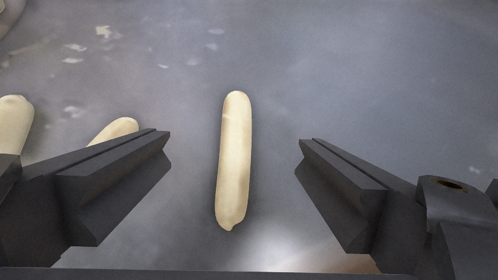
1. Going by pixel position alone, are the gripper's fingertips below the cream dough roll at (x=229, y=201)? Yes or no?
no
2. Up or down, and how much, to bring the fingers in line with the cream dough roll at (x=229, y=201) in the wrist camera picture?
4.1 cm down
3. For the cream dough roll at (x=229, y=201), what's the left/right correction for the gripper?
0.5 cm to the left
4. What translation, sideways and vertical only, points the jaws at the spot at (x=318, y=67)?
9.1 cm to the right / 6.1 cm up
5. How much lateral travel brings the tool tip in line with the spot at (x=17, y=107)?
17.5 cm to the left
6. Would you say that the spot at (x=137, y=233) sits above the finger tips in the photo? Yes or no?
no
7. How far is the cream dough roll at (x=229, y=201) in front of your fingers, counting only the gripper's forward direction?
0.8 cm
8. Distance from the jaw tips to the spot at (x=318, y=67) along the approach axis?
11.2 cm
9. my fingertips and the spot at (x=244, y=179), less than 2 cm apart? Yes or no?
no
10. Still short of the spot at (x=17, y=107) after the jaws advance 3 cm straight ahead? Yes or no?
yes
